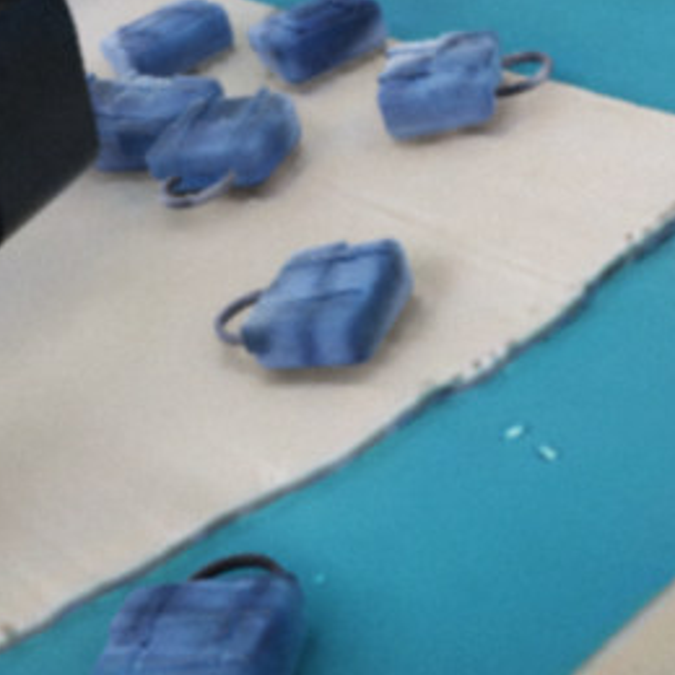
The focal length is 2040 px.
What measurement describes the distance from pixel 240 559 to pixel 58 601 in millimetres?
48

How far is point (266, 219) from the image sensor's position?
2.084ft

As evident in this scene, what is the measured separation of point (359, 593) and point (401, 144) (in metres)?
0.227

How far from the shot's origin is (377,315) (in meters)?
0.538

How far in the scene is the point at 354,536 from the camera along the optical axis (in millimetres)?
481

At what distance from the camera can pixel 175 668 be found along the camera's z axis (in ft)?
1.399

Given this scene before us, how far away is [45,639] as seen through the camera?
18.94 inches

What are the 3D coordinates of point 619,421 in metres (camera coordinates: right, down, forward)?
(0.067, 0.020, 0.489)

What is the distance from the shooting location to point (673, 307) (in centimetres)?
52.7

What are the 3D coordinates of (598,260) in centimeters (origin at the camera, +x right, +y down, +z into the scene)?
(7.0, -2.0, 55.1)

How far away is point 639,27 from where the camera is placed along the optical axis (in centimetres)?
68.5

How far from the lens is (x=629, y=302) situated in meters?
0.536

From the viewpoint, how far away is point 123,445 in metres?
0.541

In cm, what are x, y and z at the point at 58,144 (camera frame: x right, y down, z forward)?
(-6.6, -4.5, 48.1)
